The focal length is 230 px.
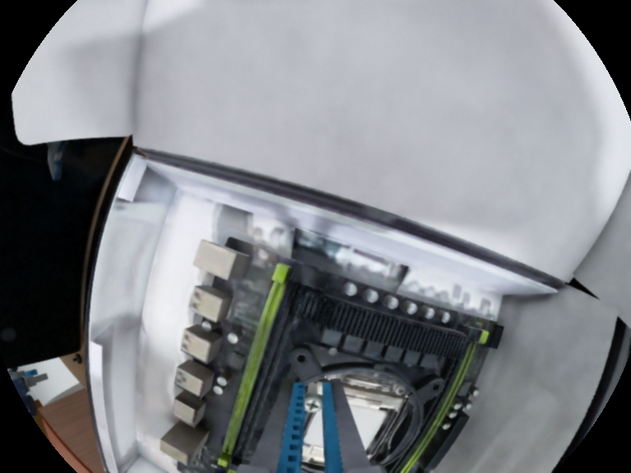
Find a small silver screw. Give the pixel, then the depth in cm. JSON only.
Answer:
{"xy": [314, 397], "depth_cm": 6.9}

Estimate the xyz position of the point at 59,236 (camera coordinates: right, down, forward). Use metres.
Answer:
(-0.184, 0.000, 0.092)

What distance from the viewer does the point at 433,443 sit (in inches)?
3.91

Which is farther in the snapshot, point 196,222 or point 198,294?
point 196,222

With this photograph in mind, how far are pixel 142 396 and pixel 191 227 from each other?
0.14m

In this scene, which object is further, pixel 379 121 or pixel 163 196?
pixel 163 196

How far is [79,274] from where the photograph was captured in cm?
11.5

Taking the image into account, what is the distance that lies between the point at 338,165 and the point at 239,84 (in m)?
0.05

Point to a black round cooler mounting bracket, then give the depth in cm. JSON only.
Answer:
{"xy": [308, 373], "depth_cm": 10.1}

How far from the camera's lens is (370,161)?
0.238 feet

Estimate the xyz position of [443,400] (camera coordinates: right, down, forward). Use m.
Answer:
(0.081, 0.104, 0.105)

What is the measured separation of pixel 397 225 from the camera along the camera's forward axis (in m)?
0.09

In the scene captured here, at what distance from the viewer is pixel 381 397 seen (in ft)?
0.34

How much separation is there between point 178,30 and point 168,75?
0.065 ft

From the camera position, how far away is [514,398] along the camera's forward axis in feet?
0.26

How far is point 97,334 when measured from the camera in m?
0.08

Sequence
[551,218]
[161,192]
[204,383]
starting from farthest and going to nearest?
[161,192] > [204,383] > [551,218]

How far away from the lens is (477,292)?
122 millimetres

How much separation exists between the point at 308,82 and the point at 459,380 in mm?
172
